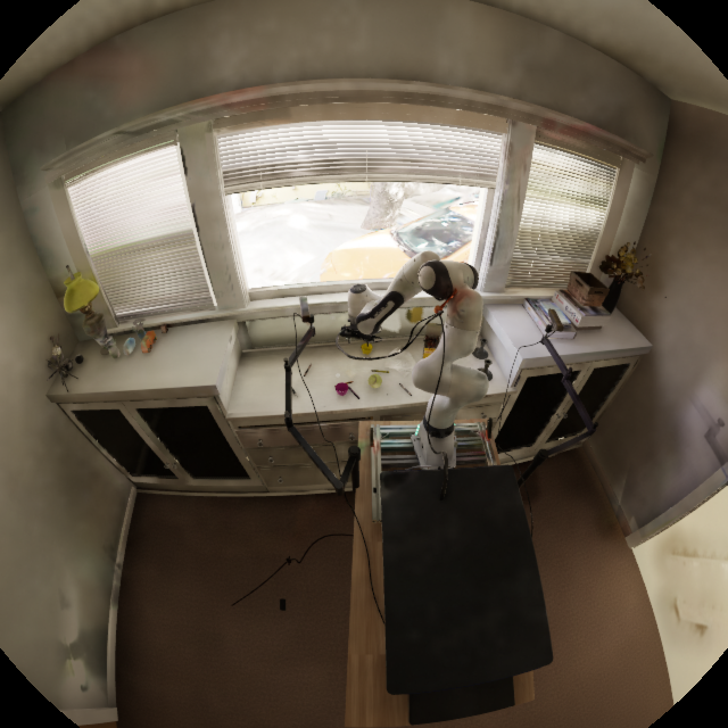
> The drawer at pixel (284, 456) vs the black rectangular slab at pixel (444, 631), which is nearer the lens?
the black rectangular slab
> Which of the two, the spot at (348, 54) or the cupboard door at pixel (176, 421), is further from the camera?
the cupboard door at pixel (176, 421)
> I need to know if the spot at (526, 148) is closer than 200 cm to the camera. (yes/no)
yes
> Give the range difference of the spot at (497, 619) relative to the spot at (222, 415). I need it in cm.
-75 cm
